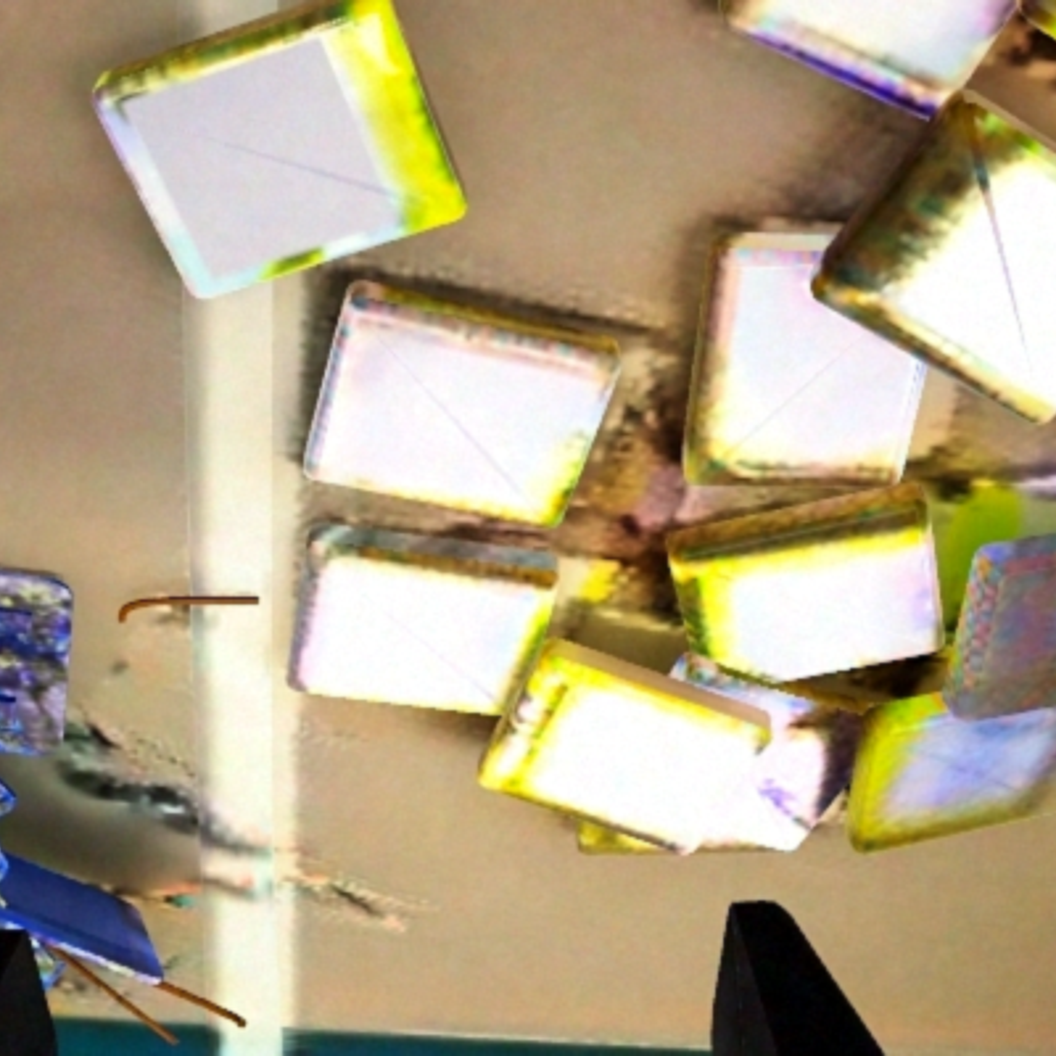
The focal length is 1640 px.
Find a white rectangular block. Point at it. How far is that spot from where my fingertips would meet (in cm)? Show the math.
Where the fingertips would meet: pixel (379, 971), depth ~ 10.6 cm
White rectangular block: pixel (471, 447), depth ~ 19.3 cm
Ahead = object depth - fingertip depth = 19.3 - 10.6 = 8.7 cm
Right of the fingertips ~ 0.6 cm
Down from the fingertips ~ -3.8 cm
Straight-line distance = sqrt(ahead**2 + right**2 + down**2) = sqrt(8.7**2 + 0.6**2 + (-3.8)**2) = 9.5 cm
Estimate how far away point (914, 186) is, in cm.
16.7
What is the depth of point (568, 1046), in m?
0.280
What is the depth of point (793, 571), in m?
0.205
